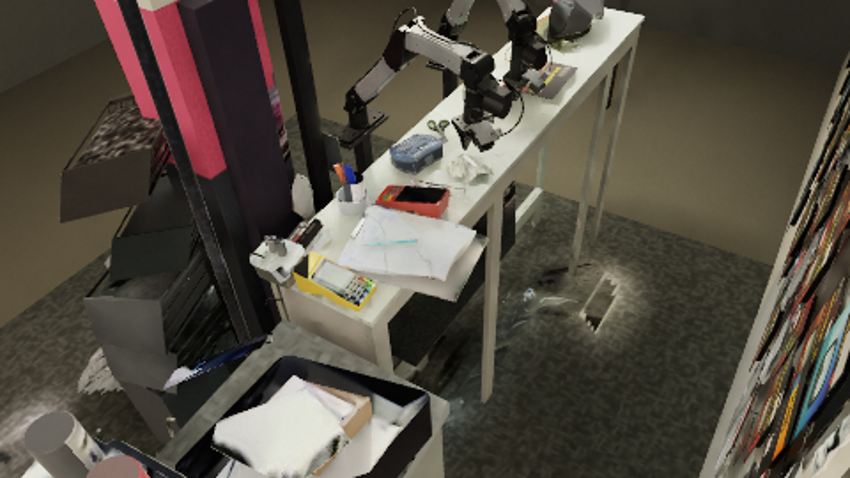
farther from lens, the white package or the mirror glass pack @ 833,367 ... The white package
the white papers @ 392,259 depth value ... 1.64 metres
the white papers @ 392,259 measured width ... 0.29 metres
